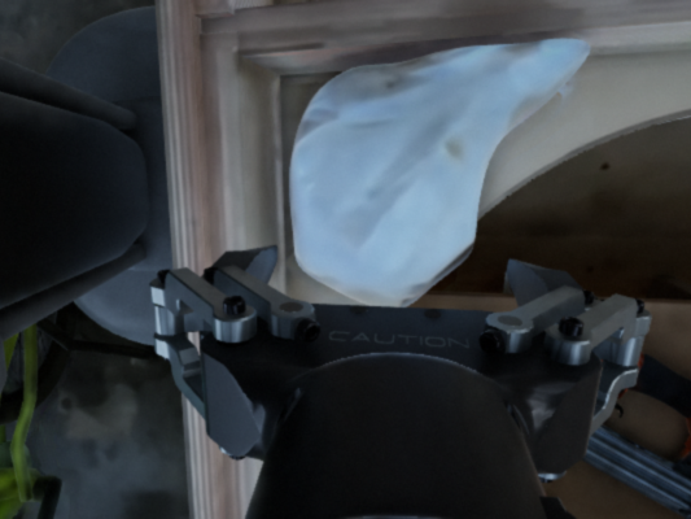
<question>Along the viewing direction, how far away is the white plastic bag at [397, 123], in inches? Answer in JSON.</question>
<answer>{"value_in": 9.0}</answer>
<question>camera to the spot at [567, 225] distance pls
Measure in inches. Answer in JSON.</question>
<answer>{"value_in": 24.6}</answer>
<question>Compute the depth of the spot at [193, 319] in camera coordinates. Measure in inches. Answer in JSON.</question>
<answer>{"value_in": 6.3}</answer>
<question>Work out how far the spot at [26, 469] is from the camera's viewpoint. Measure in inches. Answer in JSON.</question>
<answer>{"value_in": 37.3}</answer>
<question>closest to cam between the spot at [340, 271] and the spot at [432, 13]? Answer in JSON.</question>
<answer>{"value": "spot at [432, 13]"}</answer>
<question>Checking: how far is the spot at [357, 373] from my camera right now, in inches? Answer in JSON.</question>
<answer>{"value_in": 3.5}</answer>
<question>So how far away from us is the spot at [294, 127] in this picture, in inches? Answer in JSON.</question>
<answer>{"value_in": 12.0}</answer>
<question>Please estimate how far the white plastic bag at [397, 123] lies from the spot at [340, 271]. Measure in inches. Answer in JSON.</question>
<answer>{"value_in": 3.2}</answer>
